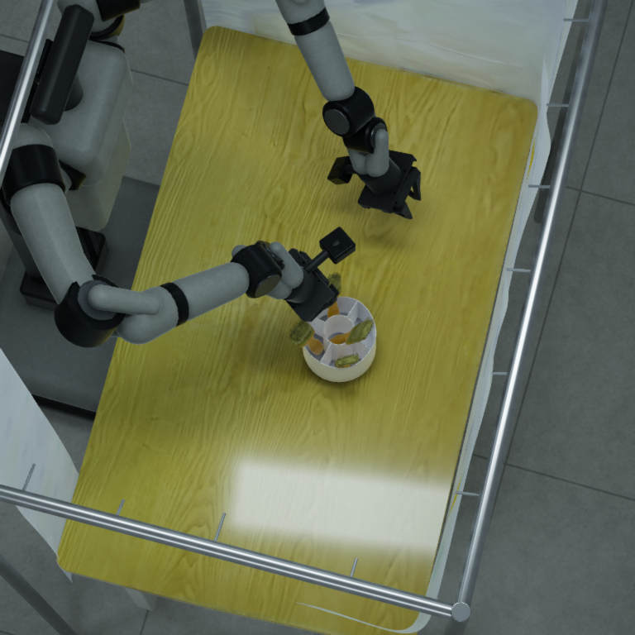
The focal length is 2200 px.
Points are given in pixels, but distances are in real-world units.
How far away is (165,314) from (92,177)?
31.2 cm

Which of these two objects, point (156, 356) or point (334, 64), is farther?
point (156, 356)

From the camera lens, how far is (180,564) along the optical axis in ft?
11.886

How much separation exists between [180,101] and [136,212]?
0.378 metres

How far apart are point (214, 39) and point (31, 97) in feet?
1.763

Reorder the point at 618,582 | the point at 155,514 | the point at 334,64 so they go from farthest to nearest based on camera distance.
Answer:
the point at 618,582
the point at 155,514
the point at 334,64

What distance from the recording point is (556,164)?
9.178 feet

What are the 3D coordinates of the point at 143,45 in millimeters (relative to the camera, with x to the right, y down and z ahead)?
(-369, -575, 4666)

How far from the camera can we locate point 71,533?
363.9cm

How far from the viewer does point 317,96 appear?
383.8cm

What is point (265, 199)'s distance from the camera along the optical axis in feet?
12.432

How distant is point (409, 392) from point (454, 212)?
32.7cm

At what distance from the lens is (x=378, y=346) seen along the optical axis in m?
3.716

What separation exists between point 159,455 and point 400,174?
62.7cm

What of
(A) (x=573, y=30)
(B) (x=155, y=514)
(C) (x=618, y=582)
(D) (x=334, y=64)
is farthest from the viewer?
(A) (x=573, y=30)

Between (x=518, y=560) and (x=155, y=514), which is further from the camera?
(x=518, y=560)

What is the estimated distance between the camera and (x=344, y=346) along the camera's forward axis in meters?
3.614

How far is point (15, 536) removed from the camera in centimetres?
438.9

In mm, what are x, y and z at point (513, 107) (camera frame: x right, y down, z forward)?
(340, -366, 3827)

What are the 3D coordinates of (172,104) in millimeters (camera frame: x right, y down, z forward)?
(-305, -447, 4629)

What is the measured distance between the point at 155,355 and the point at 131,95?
1.067 m

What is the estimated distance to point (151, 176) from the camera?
4.587 metres

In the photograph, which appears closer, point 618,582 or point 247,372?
point 247,372
